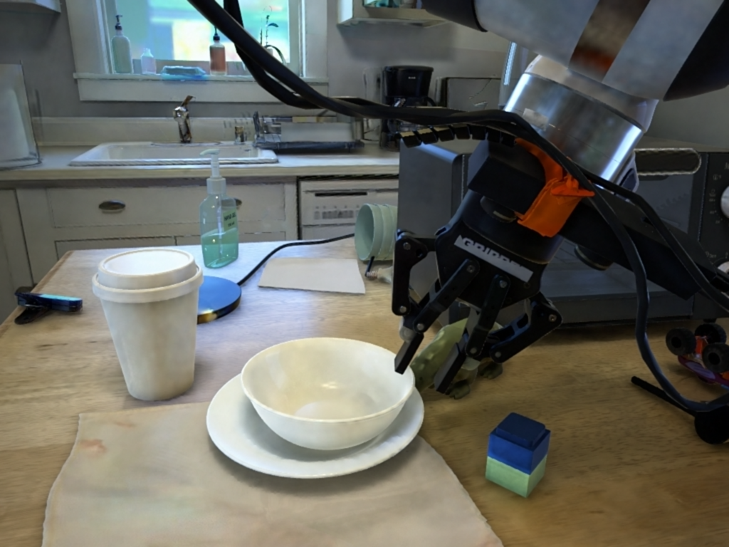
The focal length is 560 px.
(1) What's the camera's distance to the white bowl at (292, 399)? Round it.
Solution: 48 cm
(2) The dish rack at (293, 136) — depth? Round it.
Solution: 206 cm
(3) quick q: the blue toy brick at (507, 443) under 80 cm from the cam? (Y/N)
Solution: Y
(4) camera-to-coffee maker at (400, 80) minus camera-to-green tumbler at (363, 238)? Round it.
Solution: 120 cm
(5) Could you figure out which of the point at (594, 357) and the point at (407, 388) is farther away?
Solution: the point at (594, 357)
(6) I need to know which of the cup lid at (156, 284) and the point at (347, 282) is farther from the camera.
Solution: the point at (347, 282)
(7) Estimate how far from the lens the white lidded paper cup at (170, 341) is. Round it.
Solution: 47 cm
